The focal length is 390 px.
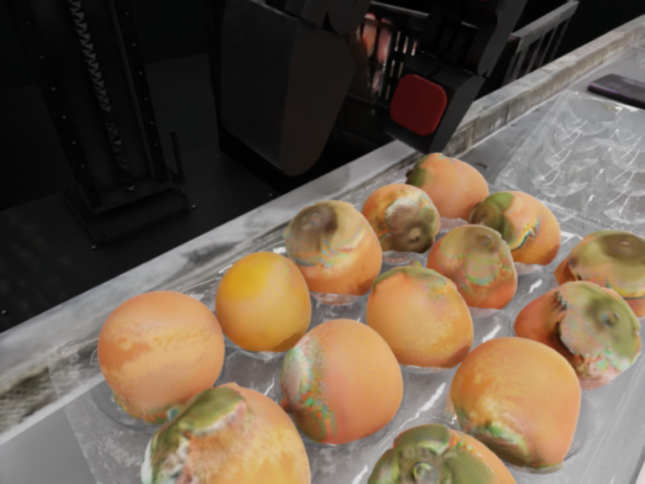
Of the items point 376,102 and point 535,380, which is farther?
point 376,102

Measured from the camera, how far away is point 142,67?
59.0 centimetres

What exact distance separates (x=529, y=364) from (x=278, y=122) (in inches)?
4.59

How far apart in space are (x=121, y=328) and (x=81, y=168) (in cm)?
59.4

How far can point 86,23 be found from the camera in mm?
544

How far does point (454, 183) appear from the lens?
0.211 metres

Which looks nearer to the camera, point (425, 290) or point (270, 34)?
point (270, 34)

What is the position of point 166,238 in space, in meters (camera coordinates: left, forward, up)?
(0.277, 0.690, 0.007)

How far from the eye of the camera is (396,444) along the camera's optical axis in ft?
0.370

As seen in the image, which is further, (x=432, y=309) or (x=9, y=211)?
(x=9, y=211)

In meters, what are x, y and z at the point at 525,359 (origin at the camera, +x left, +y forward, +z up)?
(-0.066, 0.126, -0.038)

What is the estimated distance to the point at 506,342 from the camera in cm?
13.4

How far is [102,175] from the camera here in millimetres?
670

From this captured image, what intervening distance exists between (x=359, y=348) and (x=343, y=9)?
10.9 centimetres

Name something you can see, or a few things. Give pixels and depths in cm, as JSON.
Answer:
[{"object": "orange persimmon", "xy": [324, 370], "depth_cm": 12.3}]

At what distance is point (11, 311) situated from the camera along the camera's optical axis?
1.814ft

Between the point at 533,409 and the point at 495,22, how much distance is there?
0.190 m

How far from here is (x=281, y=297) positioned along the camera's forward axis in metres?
0.144
